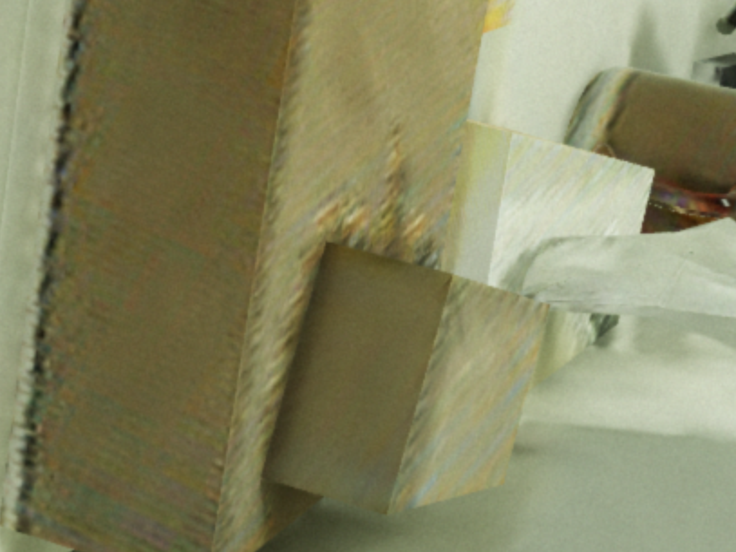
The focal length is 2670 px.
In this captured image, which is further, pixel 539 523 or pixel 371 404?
pixel 539 523

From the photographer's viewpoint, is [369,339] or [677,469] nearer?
[369,339]

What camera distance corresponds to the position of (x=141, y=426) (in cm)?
86.6

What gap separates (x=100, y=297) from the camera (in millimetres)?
863

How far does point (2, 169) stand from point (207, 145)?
0.214ft

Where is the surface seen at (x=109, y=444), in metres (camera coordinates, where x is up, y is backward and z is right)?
(-0.055, -0.872, -0.085)

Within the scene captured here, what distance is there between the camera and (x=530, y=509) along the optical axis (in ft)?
3.454

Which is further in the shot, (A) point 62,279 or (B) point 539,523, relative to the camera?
(B) point 539,523

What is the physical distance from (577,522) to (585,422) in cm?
12.4

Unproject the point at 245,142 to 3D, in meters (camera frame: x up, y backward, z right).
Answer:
(0.042, -0.833, -0.038)

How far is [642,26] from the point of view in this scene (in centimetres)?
152.9

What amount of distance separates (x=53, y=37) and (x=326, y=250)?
0.120 metres

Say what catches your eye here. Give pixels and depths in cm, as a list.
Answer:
- small carton (396, 424): 88.0 cm

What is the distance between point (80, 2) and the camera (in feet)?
2.772

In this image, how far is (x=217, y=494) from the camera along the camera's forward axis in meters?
0.861

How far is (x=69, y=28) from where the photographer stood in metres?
0.848

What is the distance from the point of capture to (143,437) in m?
0.867

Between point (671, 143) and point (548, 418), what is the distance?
0.289 metres
